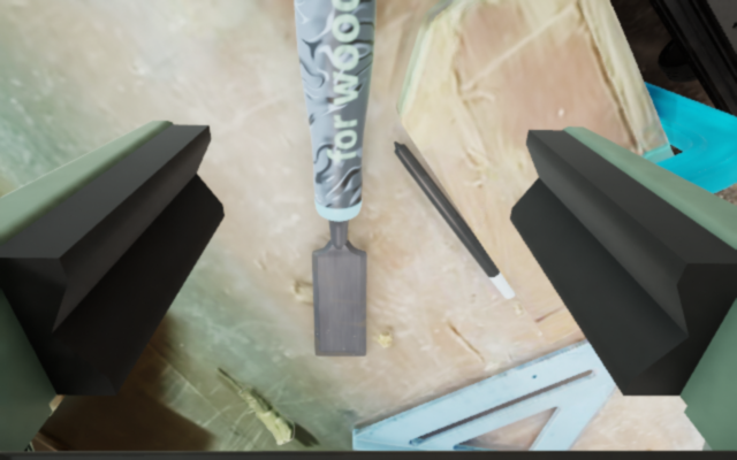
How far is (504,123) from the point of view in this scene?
188mm

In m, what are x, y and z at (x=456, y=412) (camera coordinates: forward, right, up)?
(0.330, 0.069, -0.144)

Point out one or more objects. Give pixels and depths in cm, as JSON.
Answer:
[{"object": "wood chisel", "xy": [336, 274], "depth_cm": 25.7}, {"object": "black marker pen", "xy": [461, 228], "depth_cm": 24.6}, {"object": "long wood chip", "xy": [272, 414], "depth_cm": 32.9}]

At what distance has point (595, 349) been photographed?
6.2 cm

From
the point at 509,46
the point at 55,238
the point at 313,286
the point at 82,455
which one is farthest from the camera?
the point at 313,286

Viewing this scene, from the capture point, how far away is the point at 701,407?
0.170ft

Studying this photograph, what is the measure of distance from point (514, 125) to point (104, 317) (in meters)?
0.18

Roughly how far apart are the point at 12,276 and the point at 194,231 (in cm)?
3.7

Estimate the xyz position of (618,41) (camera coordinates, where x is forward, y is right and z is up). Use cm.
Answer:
(17.6, 10.5, 7.9)

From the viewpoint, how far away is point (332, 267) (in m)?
0.25

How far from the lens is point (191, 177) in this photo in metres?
0.09

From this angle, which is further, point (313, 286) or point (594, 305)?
point (313, 286)

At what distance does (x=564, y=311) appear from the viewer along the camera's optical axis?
0.24 m

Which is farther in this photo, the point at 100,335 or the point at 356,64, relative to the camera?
the point at 356,64

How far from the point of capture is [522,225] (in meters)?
0.09

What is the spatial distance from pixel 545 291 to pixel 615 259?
0.605ft

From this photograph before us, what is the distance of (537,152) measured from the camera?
0.273 feet

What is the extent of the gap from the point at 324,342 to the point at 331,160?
0.15m
